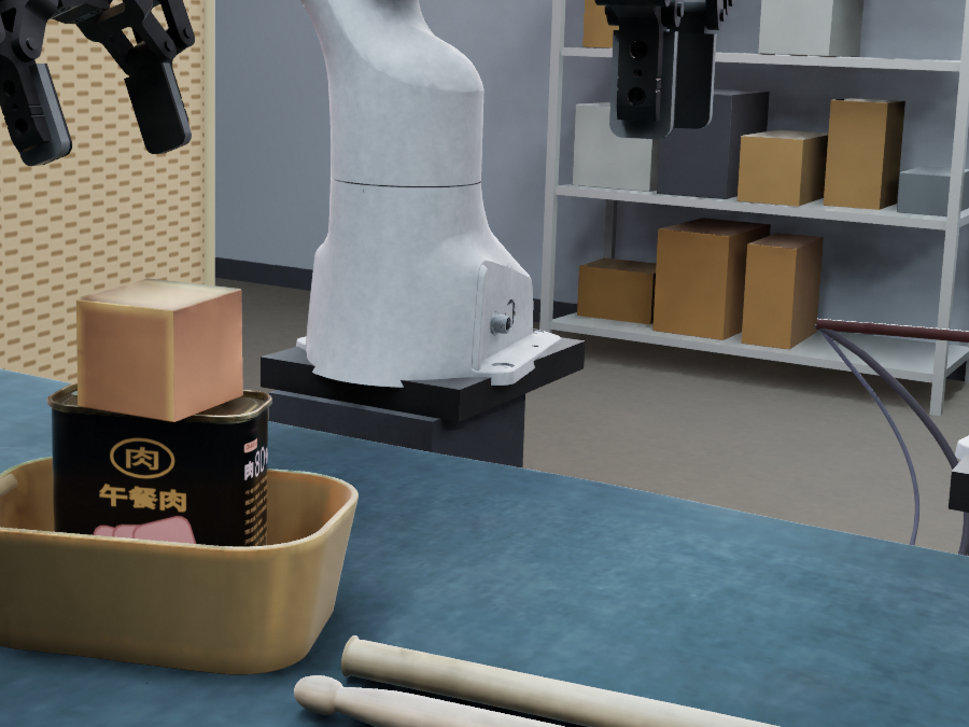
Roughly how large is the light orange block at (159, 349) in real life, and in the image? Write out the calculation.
Real size ≈ 7.1 cm
Opposite edges: (76, 351), (242, 349)
Apparent size = √((242 − 76)² + (351 − 349)²) = 166 px
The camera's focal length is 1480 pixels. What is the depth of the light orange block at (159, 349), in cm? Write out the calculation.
Depth = focal length × real size ÷ apparent size = 1480 × 7.1 ÷ 166 = 63.3 cm
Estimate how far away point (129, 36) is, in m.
1.79
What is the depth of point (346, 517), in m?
0.65
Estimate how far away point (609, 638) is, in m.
0.66
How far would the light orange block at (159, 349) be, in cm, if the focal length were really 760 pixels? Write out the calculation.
Depth = focal length × real size ÷ apparent size = 760 × 7.1 ÷ 166 = 32.5 cm
